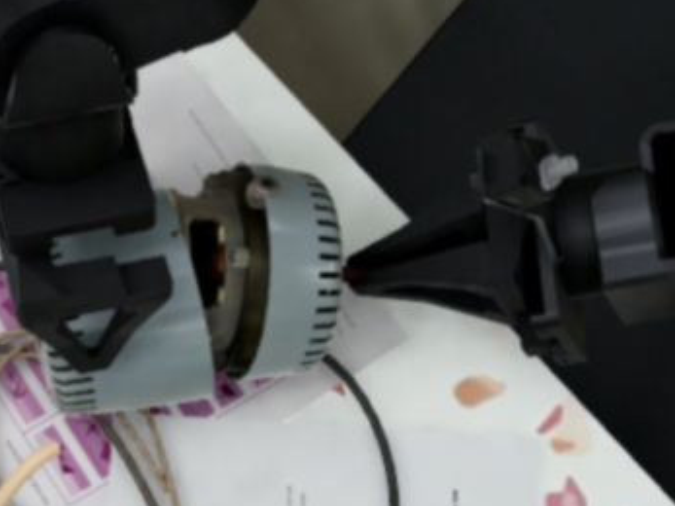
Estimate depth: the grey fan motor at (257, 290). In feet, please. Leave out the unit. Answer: 4.4
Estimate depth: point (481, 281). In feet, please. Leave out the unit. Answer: 4.4
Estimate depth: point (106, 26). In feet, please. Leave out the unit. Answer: 3.9
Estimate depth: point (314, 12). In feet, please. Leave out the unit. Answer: 7.5
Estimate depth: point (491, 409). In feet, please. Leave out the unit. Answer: 4.7
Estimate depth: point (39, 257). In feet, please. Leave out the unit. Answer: 4.1
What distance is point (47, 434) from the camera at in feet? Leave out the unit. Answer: 4.6
